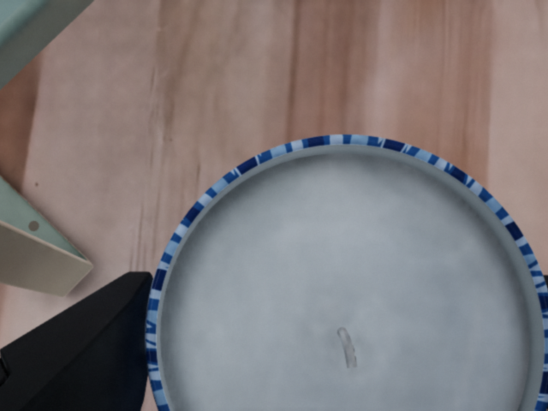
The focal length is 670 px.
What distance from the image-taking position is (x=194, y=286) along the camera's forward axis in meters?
0.103

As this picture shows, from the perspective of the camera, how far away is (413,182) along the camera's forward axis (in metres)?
0.106

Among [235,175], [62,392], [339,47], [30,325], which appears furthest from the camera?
[339,47]

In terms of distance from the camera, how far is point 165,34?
26.4 cm

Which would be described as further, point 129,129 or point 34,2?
point 129,129

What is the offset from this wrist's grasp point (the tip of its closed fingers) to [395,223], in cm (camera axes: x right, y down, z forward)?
(0.9, -1.5, -1.0)

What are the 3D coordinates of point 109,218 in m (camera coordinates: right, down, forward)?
(-0.062, 0.005, 0.250)

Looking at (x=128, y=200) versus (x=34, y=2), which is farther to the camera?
(x=128, y=200)

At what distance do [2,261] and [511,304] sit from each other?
0.413 feet

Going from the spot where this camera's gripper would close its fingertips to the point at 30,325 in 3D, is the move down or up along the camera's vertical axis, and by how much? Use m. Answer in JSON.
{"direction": "down", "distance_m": 0.026}

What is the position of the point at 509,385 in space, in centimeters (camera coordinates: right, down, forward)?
(3.5, 2.7, 10.0)

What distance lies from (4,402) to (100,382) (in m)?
0.019

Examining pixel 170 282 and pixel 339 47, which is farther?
pixel 339 47

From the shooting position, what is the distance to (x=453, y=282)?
10.4 centimetres

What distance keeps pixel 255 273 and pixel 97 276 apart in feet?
0.512

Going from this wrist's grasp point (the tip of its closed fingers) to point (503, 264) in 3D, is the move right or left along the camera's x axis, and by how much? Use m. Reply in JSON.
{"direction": "right", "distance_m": 0.025}

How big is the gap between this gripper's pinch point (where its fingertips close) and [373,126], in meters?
0.152

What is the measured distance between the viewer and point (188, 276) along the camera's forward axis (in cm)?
10.3

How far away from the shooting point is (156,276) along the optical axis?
0.095m

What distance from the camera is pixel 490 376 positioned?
0.331 ft

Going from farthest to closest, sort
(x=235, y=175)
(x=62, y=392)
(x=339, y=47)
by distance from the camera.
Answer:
1. (x=339, y=47)
2. (x=235, y=175)
3. (x=62, y=392)

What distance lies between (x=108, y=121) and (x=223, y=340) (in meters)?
0.173

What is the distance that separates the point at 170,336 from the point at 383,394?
0.109 ft

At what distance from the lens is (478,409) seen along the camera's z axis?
100 mm

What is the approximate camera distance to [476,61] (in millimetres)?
263

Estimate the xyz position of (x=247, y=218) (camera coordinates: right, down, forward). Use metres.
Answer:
(-0.004, 0.002, 0.105)
